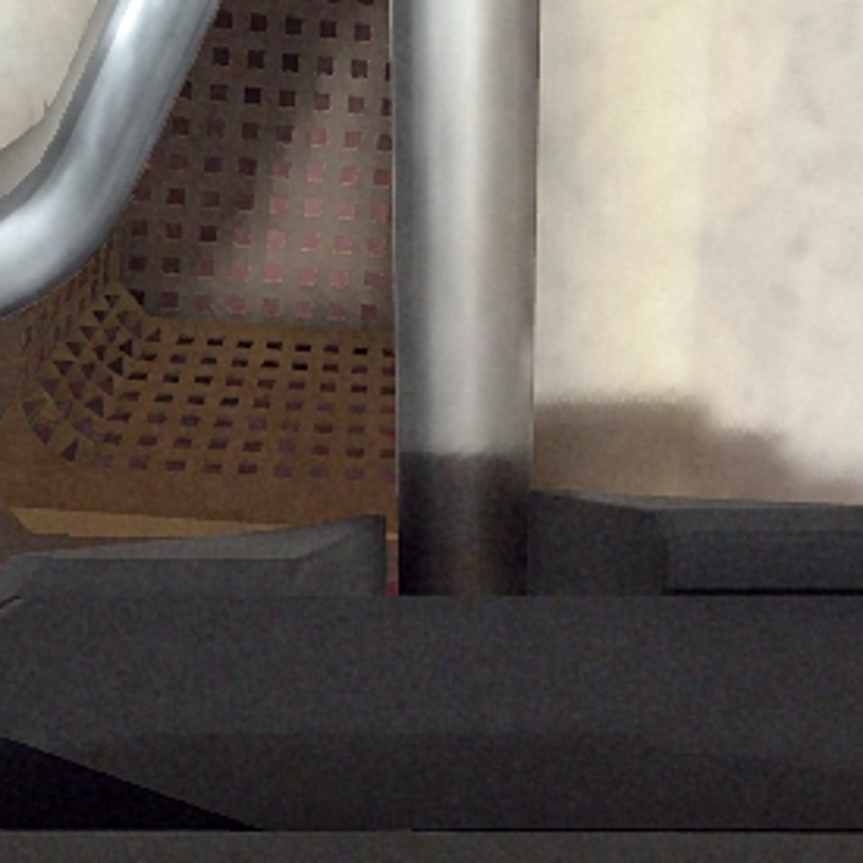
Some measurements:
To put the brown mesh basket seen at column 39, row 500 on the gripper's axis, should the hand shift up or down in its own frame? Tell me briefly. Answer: Shift down.
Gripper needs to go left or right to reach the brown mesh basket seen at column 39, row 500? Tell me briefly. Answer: Left, that's it.
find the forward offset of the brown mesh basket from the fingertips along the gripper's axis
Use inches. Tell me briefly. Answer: 10.6 inches more.
